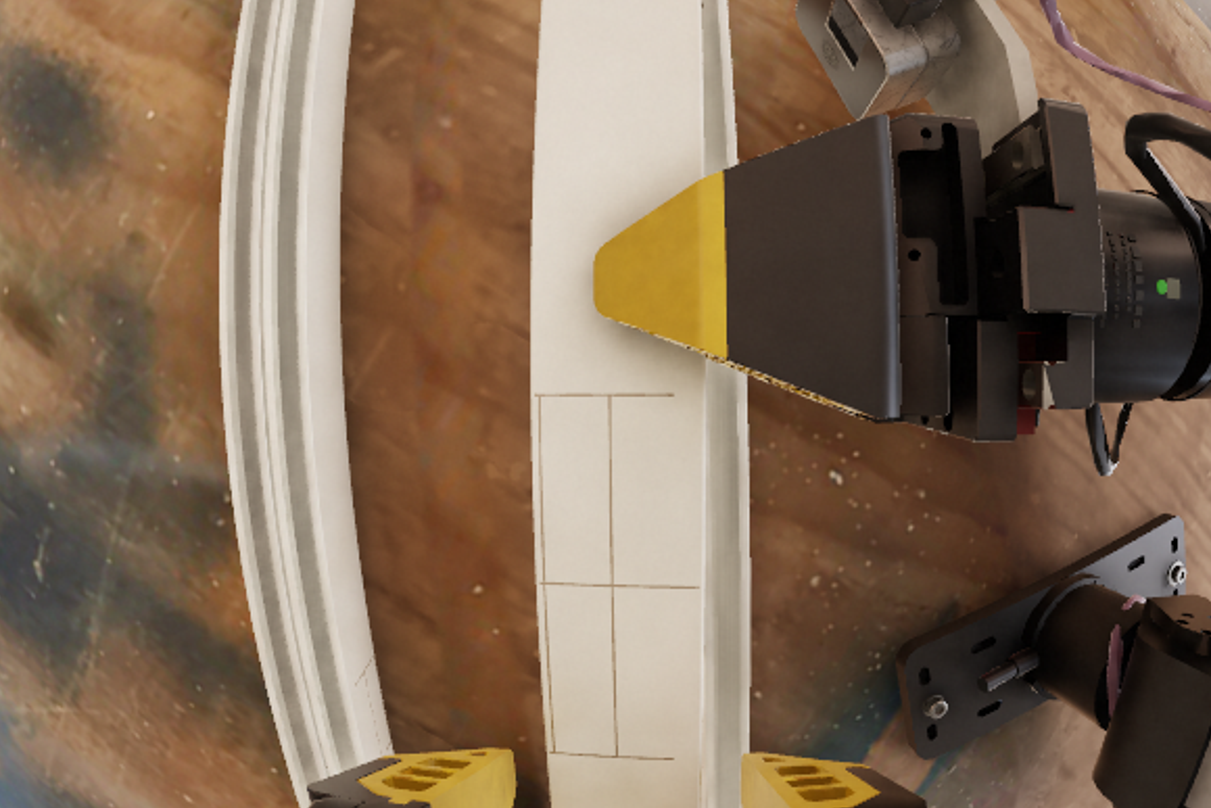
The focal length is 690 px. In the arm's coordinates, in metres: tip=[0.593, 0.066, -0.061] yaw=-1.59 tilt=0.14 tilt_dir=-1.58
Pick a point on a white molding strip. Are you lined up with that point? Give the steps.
White molding strip: at (316, 343)
Where the gripper would land: (623, 752)
Offset right in the image ≈ -0.107 m
Offset up in the image ≈ 0.117 m
Image right, in the arm's axes = (cos(yaw), sin(yaw)) = (cos(-1.59), sin(-1.59)) = (-0.019, -1.000)
Image up, in the arm's axes = (-sin(yaw), cos(yaw)) = (1.000, -0.019)
Move = offset right × image right + offset up × image up = -0.107 × (-0.019, -1.000) + 0.117 × (1.000, -0.019) = (0.119, 0.105) m
New position = tip + move = (0.593, 0.066) + (0.119, 0.105) = (0.712, 0.171) m
Distance to move = √(0.119² + 0.105²) = 0.159 m
Lined up (within 0.02 m)? 0.159 ≥ 0.02, so no
